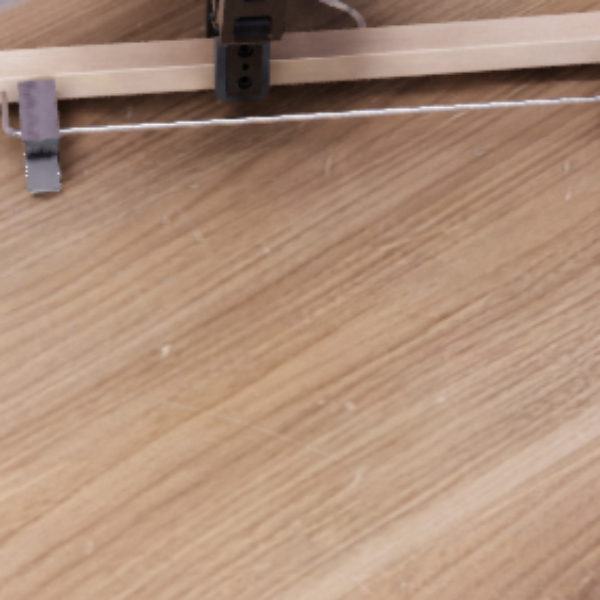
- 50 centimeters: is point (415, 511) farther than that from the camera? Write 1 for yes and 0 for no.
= 1
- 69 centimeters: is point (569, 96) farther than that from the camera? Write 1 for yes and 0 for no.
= 1
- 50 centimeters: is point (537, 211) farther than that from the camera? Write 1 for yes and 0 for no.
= 1
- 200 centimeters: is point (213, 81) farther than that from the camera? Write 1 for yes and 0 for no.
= 0
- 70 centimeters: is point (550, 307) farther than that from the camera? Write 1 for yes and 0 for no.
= 1
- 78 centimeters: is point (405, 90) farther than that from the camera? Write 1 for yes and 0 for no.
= 1
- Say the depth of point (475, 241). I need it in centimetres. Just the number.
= 94.9
